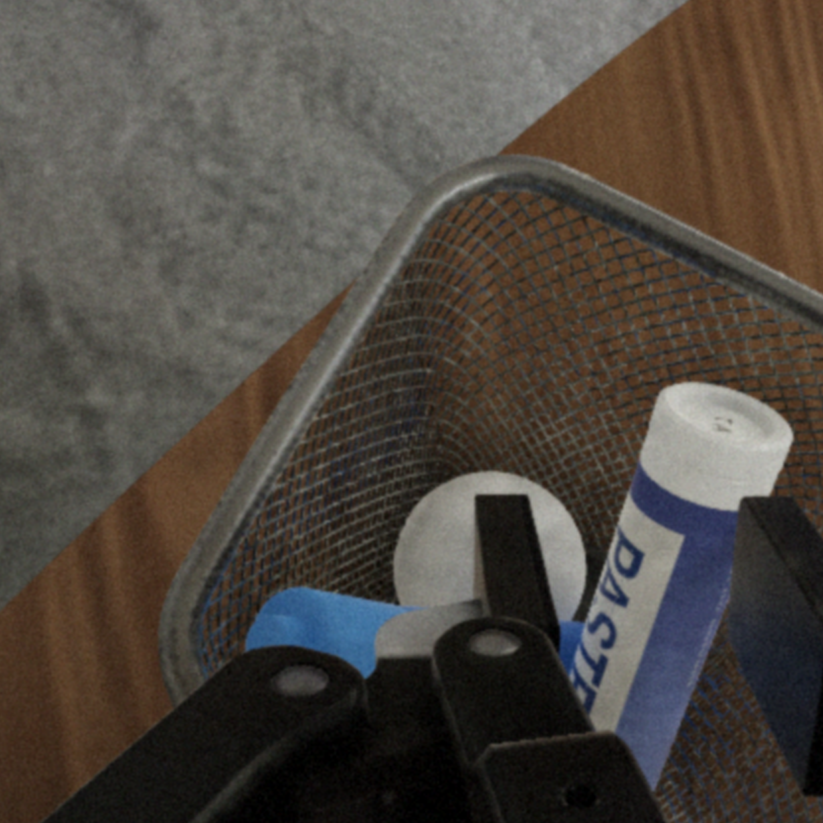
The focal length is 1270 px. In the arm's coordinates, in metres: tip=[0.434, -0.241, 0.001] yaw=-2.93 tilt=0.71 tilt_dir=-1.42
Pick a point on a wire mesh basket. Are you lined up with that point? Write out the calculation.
Wire mesh basket: at (580, 192)
Going straight down, the gripper lands at: (551, 651)
Offset right in the image ≈ -0.004 m
Offset up in the image ≈ 0.059 m
Image right, in the arm's axes = (cos(yaw), sin(yaw)) = (cos(-2.93), sin(-2.93)) = (-0.978, -0.210)
Image up, in the arm's axes = (-sin(yaw), cos(yaw)) = (0.210, -0.978)
Move = offset right · image right + offset up · image up = -0.004 · (-0.978, -0.210) + 0.059 · (0.210, -0.978) = (0.016, -0.057) m
Goal = tip + move = (0.434, -0.241) + (0.016, -0.057) = (0.450, -0.298) m
Distance to move = √(0.016² + (-0.057)²) = 0.059 m
Lined up (within 0.02 m)? 0.059 ≥ 0.02, so no
